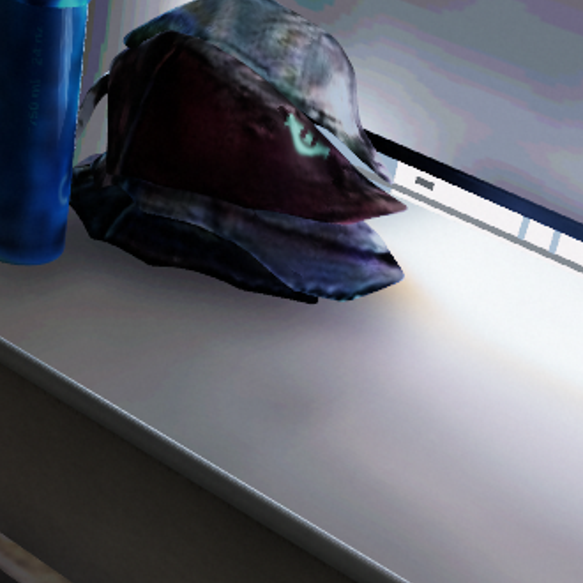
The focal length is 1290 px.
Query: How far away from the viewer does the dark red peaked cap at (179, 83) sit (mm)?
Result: The estimated depth of the dark red peaked cap at (179, 83) from the camera is 996mm.
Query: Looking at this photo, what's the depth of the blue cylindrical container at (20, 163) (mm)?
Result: The distance from the camera to the blue cylindrical container at (20, 163) is 979mm.
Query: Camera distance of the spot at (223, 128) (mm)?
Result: From where the picture was taken, the spot at (223, 128) is about 977mm away.
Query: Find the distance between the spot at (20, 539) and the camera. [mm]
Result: The estimated depth of the spot at (20, 539) from the camera is 987mm.
